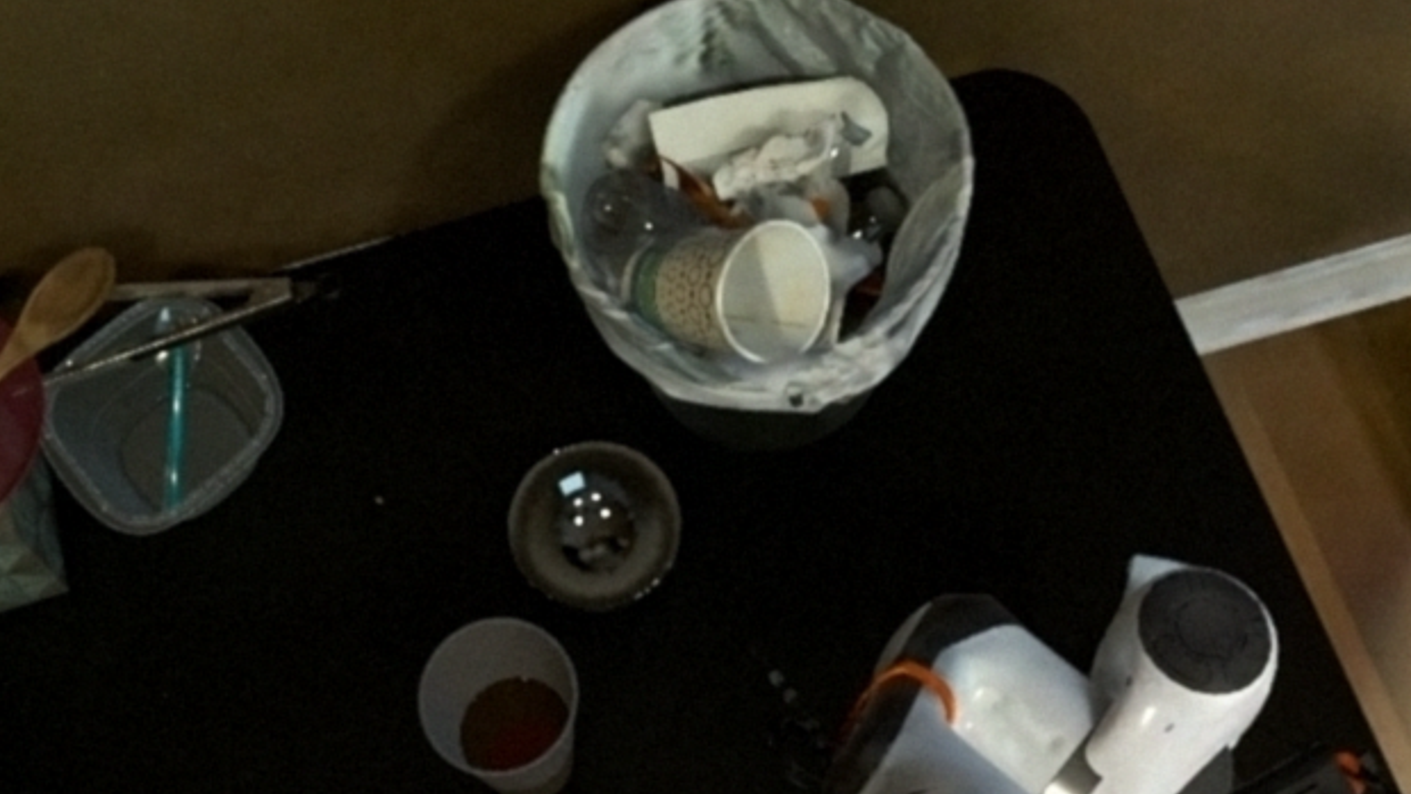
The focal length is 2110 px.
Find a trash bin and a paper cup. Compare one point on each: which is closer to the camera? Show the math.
Trash bin: pixel (724, 21), depth ≈ 143.3 cm
Paper cup: pixel (672, 301), depth ≈ 128.7 cm
Compare the depths: 128.7 < 143.3
Closer: paper cup
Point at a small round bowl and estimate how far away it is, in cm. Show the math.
Location: (590, 553)
Opposite edges: (507, 526), (679, 526)
Size in the image = 679 - 507 = 172 px
True size ≈ 12.2 cm
Depth = focal length × true size / size in the image = 2110 × 12.2 / 172 = 149.7 cm
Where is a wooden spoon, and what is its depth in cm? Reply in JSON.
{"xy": [76, 271], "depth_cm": 149.3}
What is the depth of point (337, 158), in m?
1.552
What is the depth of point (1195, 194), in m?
2.006
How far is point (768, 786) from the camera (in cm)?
143.6
